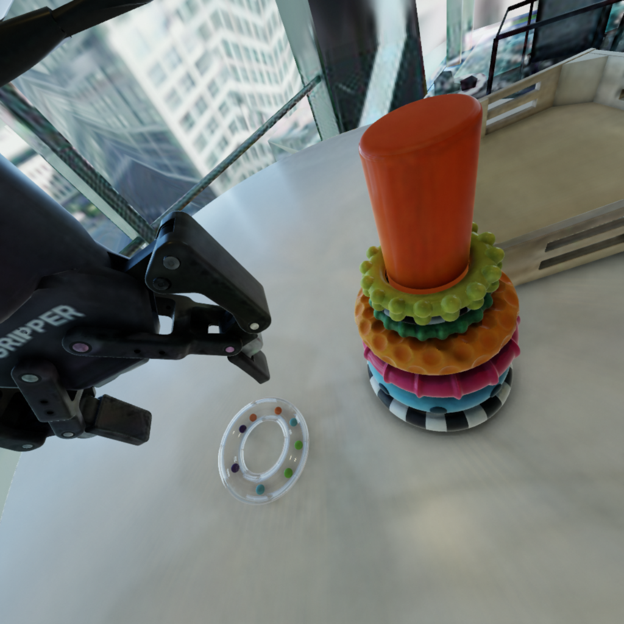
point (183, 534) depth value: 22.4 centimeters.
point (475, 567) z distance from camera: 15.5 centimeters.
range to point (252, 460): 24.0 centimeters.
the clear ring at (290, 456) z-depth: 20.9 centimeters.
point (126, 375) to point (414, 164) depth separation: 29.3 centimeters.
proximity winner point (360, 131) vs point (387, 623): Point (387, 623).
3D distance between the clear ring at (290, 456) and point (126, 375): 29.7 centimeters.
